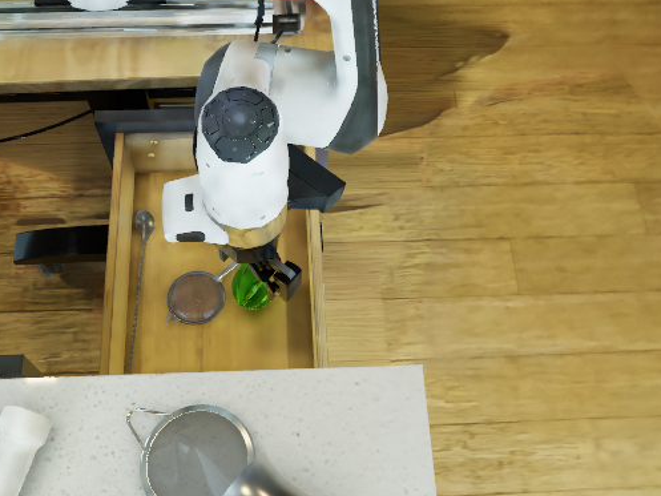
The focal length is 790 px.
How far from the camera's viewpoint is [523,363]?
1.667 m

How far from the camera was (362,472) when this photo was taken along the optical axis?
0.663 m

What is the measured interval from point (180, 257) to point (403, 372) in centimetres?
46.5

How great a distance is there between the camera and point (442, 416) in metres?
1.611

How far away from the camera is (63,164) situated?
180.1 centimetres

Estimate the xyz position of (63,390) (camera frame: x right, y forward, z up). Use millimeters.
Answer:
(-230, 676, -122)

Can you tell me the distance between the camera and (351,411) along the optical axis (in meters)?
0.684

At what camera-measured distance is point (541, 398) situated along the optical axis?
1639 mm

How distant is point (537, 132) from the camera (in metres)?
1.912

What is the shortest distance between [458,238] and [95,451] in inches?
48.71

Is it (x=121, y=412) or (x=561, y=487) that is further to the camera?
(x=561, y=487)

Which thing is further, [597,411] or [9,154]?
[9,154]

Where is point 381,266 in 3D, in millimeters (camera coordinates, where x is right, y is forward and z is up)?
(111, 1741, -41)

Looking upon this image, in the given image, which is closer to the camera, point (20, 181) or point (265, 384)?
point (265, 384)

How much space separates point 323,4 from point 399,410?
0.349 meters

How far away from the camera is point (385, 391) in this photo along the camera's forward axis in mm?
692

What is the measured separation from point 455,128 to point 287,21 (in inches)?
37.13
